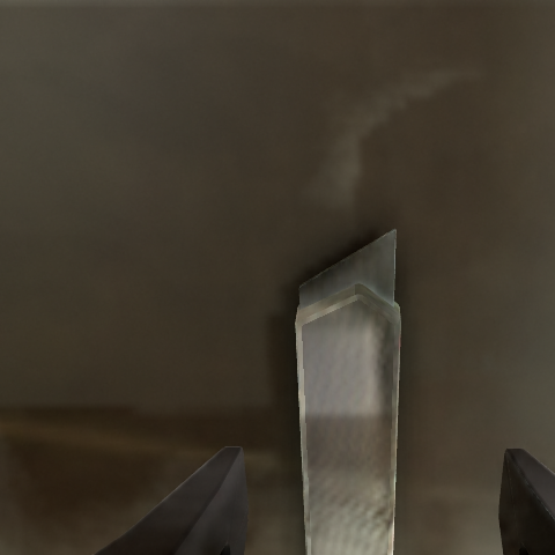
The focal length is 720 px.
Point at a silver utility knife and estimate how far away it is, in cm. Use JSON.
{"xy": [343, 355], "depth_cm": 12.7}
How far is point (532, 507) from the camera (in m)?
0.094
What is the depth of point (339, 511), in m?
0.145
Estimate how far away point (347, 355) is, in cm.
12.7
